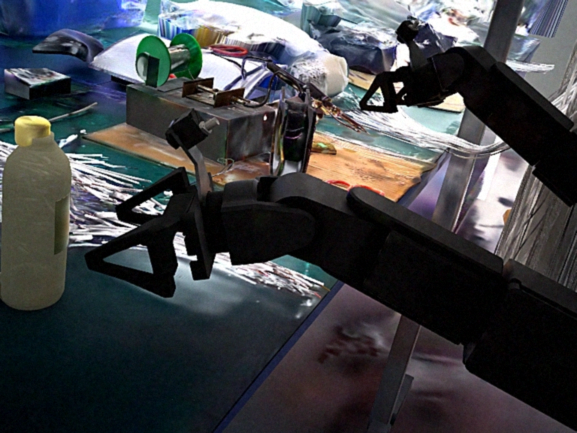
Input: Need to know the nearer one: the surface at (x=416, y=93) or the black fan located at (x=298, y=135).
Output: the black fan located at (x=298, y=135)
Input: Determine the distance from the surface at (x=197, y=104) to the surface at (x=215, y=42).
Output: around 47.2 cm
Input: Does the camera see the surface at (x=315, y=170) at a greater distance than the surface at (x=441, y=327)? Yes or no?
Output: yes
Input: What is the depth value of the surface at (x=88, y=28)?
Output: around 168.7 cm
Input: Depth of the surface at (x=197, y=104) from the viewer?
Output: around 109.4 cm
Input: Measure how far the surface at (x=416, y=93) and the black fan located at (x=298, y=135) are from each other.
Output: around 26.9 cm
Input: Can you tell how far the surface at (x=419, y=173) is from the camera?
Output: around 119.0 cm
